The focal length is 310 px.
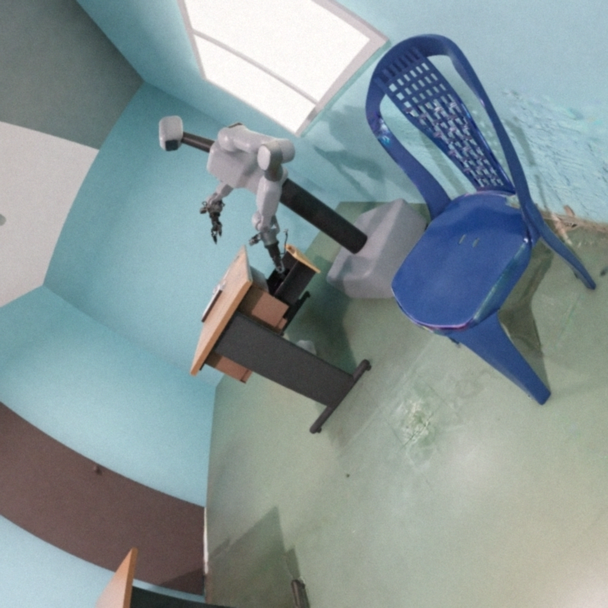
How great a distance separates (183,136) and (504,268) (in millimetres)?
1462

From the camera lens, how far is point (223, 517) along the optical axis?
1.786 metres

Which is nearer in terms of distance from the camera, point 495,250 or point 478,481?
point 495,250

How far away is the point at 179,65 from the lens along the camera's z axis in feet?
5.367

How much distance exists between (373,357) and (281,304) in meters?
0.529

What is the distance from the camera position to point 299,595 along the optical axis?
2.717ft

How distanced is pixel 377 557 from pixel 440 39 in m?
1.394

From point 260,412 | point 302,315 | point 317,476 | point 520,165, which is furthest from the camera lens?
point 302,315

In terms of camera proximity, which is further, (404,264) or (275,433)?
(275,433)

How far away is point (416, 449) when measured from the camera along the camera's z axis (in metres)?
0.940

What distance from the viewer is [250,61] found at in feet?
3.666

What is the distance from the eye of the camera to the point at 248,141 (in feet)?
3.393

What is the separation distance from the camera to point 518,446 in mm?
632

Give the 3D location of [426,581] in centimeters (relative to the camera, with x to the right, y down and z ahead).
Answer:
(35.7, 81.0, 57.9)

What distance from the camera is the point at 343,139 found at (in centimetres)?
159.6

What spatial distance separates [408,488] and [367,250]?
111.3cm

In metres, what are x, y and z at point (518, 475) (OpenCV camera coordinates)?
(0.571, 0.457, 0.585)

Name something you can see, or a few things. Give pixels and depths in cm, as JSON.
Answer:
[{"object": "blue plastic chair", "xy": [465, 298], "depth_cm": 59.1}]
